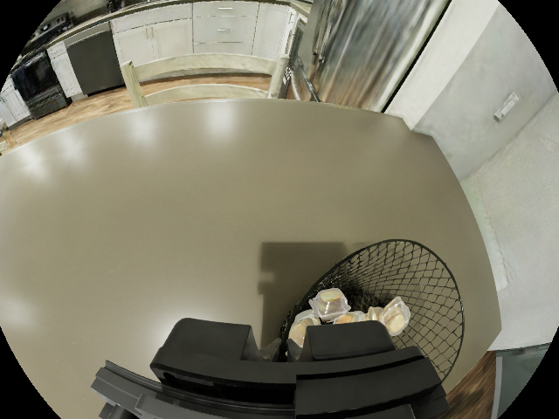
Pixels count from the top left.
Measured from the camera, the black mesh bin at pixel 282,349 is 10.6 cm away.
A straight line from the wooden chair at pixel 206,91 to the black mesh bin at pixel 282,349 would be 64.0 cm long.
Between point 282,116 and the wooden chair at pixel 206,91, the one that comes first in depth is point 282,116.
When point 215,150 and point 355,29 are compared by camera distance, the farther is point 355,29.
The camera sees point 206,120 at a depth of 33.2 cm.
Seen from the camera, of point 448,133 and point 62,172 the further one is point 448,133.
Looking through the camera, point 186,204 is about 25.7 cm away.
